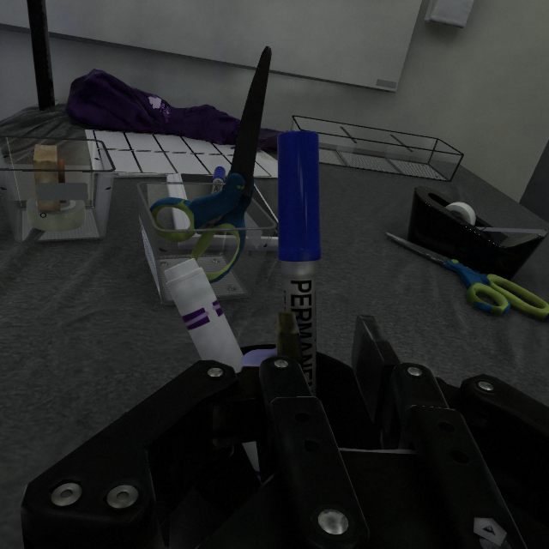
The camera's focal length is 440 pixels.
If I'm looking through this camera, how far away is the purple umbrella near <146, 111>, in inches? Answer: 31.0 inches
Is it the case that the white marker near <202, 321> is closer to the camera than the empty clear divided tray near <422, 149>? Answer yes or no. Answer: yes
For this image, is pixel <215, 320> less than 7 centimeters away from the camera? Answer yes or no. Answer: no
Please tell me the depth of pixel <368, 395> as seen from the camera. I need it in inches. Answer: 5.8 inches
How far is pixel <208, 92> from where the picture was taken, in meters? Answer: 0.918 meters
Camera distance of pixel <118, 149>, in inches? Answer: 27.4 inches
